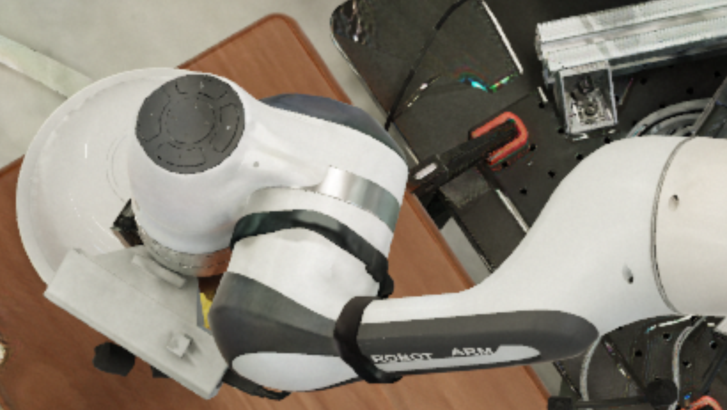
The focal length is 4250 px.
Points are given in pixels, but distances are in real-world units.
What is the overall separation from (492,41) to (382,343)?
0.639 meters

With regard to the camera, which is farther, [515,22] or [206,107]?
[515,22]

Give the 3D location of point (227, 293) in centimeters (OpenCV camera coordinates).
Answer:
(-8.5, 5.6, 268.0)

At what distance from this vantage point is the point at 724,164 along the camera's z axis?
255.8 cm

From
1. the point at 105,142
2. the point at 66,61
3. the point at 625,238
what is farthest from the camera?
the point at 66,61

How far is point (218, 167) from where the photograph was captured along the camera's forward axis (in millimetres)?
2660

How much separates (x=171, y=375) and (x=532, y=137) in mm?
493

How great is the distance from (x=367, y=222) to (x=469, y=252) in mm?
1257

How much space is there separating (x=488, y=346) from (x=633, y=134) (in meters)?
0.594

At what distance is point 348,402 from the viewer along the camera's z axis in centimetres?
308.4

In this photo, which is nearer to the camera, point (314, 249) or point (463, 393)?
point (314, 249)

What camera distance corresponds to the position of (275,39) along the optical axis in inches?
125.35

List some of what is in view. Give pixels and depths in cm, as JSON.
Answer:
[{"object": "grey cable", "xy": [664, 112], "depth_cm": 318.6}]

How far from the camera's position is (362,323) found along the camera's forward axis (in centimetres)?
264.4

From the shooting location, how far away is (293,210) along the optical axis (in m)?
2.683

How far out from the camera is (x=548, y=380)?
3.903 meters

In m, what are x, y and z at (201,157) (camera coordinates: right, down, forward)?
(-0.101, -0.030, 2.659)

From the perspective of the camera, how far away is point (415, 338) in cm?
262.7
